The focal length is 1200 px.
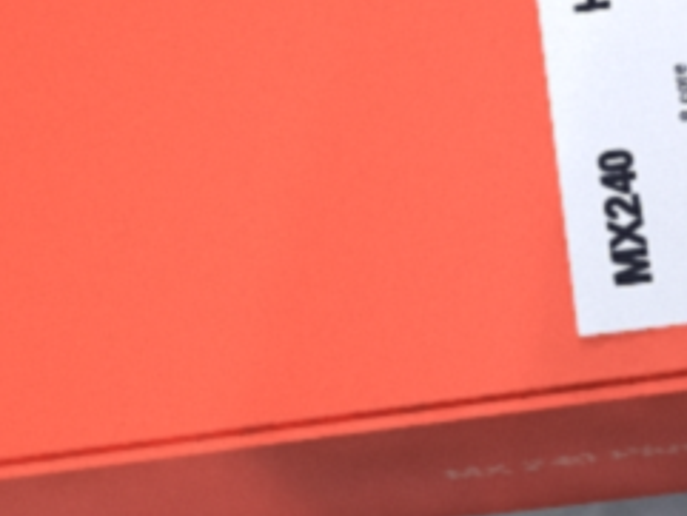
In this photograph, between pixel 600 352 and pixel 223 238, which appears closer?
pixel 600 352

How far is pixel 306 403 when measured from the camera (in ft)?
0.480

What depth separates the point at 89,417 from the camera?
15.4 centimetres

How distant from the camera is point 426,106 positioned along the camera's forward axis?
0.520 ft

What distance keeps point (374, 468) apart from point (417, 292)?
0.086ft

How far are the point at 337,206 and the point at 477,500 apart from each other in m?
0.050

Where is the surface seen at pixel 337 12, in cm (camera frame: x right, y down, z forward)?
(-0.1, -3.5, 16.9)

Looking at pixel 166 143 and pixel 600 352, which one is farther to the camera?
pixel 166 143

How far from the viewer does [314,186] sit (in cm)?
15.9

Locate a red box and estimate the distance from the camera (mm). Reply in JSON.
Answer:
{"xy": [443, 483], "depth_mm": 166}

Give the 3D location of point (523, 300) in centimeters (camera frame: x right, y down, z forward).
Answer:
(2.2, 0.5, 14.3)

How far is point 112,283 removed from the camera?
162 millimetres

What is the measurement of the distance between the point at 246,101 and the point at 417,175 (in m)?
0.029

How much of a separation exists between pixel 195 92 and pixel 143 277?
0.028 metres

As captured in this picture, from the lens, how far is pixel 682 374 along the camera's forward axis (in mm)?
136

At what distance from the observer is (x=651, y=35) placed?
15.2 centimetres

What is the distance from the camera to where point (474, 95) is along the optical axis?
0.157 metres
